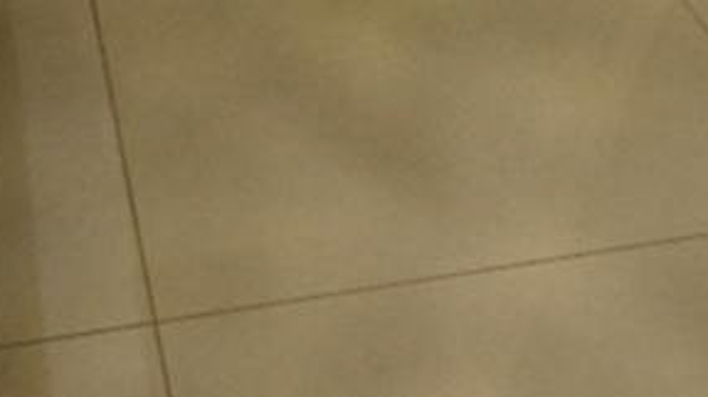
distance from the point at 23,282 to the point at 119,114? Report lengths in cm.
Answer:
18.3 cm
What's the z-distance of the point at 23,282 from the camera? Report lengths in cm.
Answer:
67.0 cm
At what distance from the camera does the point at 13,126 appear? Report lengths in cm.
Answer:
77.4 cm
